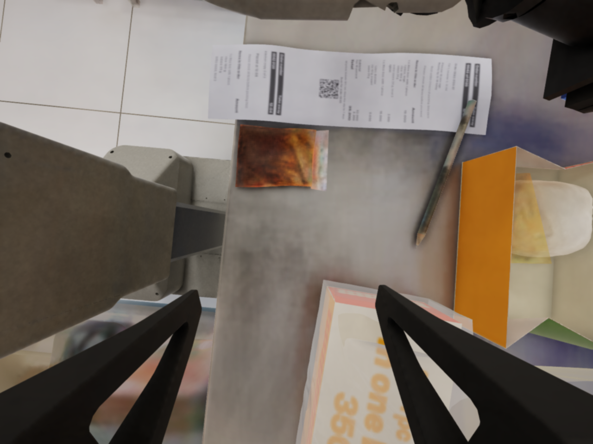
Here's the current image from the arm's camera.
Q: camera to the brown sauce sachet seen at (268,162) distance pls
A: roughly 9.5 inches
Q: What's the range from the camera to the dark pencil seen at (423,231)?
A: roughly 9.4 inches
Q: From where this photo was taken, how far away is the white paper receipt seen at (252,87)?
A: roughly 9.6 inches
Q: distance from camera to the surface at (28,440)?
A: roughly 1.7 inches
